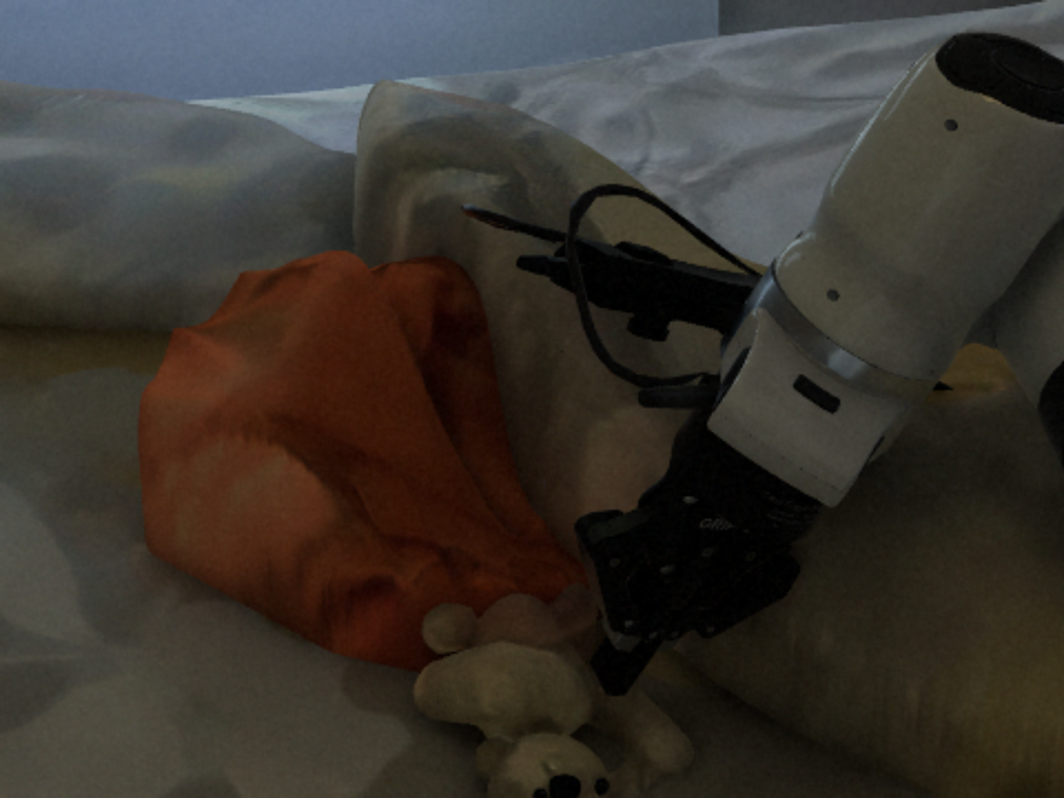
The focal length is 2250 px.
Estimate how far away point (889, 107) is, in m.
0.910
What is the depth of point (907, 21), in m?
1.790
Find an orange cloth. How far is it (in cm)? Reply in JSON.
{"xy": [318, 475], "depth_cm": 111.2}
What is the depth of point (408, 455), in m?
1.161
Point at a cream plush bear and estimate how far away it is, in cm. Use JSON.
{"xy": [524, 692], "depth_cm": 105.5}
